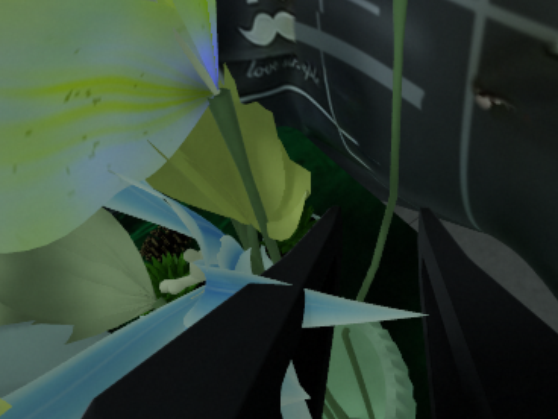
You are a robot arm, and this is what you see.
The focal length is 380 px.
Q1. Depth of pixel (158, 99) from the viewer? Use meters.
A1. Maybe 0.088 meters.

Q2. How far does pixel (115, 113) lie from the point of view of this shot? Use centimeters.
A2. Roughly 8.3 centimeters from the viewpoint.

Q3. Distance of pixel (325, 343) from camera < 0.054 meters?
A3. no

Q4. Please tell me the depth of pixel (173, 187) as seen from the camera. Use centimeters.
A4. Close to 12.7 centimeters.

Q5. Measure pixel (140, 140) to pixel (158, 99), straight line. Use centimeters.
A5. Around 0.9 centimeters, point to point.

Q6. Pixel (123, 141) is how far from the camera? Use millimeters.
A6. Estimated at 86 millimeters.

